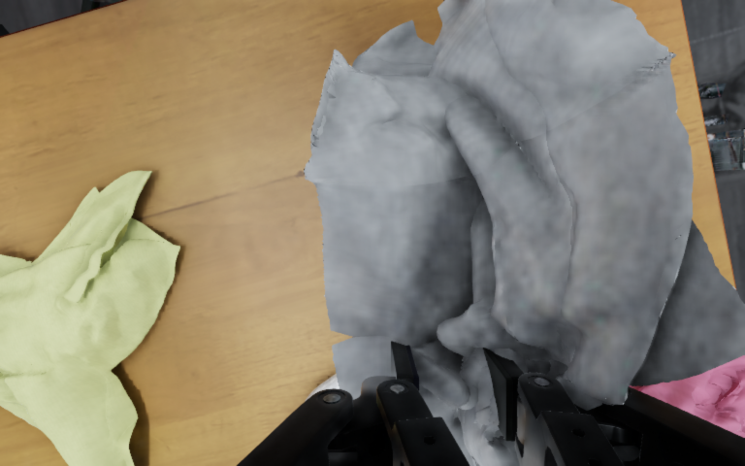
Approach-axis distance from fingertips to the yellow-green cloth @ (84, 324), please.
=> Approx. 104 mm.
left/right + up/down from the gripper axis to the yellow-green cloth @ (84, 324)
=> 215 mm left and 25 mm down.
